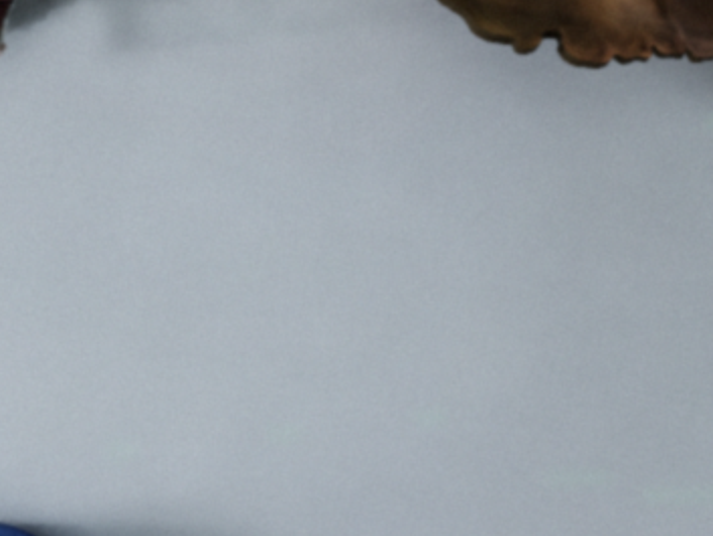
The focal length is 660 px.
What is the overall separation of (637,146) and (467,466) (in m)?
0.130

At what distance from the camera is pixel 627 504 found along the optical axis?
0.207m

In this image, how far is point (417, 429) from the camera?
21.1 centimetres

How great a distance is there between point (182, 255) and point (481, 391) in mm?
110

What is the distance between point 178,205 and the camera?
0.727 ft

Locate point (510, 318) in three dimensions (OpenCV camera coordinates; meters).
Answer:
(0.051, 0.016, 0.216)

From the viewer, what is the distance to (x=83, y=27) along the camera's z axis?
23.2 cm

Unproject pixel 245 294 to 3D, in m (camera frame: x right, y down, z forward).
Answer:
(-0.037, 0.008, 0.217)

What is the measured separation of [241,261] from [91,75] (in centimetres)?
9.4

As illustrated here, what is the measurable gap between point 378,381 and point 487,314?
1.68 inches

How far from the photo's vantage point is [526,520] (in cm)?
20.7

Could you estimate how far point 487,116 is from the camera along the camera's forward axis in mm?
227

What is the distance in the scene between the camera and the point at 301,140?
0.738ft

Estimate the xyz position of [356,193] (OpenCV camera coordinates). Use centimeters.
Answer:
(0.0, -2.5, 22.2)

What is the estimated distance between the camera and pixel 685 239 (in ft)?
0.725

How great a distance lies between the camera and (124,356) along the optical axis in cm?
21.4

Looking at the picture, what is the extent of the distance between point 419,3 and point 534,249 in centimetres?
10.0
